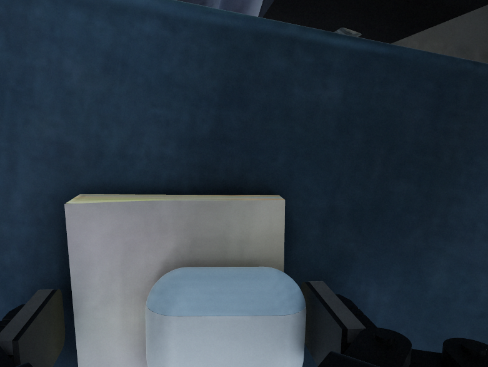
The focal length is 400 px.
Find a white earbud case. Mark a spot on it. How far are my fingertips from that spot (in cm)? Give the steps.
Where the fingertips would meet: pixel (183, 303), depth ≈ 14.9 cm
White earbud case: pixel (204, 330), depth ≈ 12.5 cm
Ahead = object depth - fingertip depth = 12.5 - 14.9 = -2.4 cm
Right of the fingertips ≈ 0.7 cm
Down from the fingertips ≈ 0.2 cm
Straight-line distance = √(ahead² + right² + down²) = √((-2.4)² + 0.7² + 0.2²) = 2.5 cm
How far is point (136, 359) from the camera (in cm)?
14.4
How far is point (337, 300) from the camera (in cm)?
12.4
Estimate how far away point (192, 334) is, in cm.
12.5
